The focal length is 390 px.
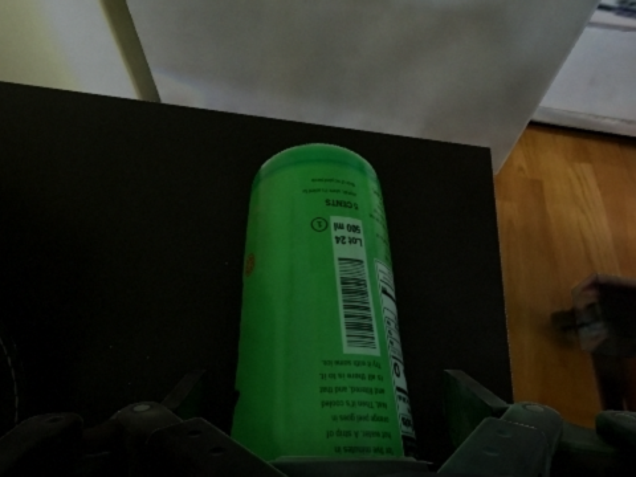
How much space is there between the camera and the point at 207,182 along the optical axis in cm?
24.9

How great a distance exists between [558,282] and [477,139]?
11.75 inches

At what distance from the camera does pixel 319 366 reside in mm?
125

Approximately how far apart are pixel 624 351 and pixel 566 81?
22.51 inches

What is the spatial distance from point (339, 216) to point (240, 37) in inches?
24.64

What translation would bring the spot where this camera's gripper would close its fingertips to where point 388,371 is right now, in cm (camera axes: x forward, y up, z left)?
(-2.7, 1.5, -2.1)

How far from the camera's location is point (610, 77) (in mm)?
850

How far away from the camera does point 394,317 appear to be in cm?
14.8

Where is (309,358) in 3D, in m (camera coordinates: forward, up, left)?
(0.127, -0.039, 0.003)

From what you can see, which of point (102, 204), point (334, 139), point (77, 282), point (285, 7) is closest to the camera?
point (77, 282)

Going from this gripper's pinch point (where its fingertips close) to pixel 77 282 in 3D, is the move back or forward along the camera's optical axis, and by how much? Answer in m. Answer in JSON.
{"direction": "forward", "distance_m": 0.050}

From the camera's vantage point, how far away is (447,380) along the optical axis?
14.1cm

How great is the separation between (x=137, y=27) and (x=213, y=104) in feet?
0.607

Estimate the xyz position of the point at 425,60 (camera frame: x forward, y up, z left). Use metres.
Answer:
(0.644, 0.289, -0.173)

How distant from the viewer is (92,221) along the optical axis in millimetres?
229

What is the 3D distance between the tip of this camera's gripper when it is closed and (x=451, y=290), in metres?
0.094

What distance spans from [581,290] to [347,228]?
69.3cm

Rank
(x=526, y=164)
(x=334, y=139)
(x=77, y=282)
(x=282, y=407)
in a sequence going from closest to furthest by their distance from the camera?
(x=282, y=407) → (x=77, y=282) → (x=334, y=139) → (x=526, y=164)

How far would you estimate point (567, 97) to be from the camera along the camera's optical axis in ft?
2.959

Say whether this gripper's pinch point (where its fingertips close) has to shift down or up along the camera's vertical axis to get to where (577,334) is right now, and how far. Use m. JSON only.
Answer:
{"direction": "down", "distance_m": 0.101}

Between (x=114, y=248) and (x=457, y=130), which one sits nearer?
(x=114, y=248)

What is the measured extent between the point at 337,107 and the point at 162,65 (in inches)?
13.62

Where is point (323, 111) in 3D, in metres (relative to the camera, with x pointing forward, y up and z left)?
(0.763, 0.246, -0.010)

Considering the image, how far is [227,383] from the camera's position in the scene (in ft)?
0.596

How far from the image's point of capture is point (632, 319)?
619 millimetres

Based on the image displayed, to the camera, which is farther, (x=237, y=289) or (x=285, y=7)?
(x=285, y=7)

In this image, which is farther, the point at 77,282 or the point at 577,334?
the point at 577,334
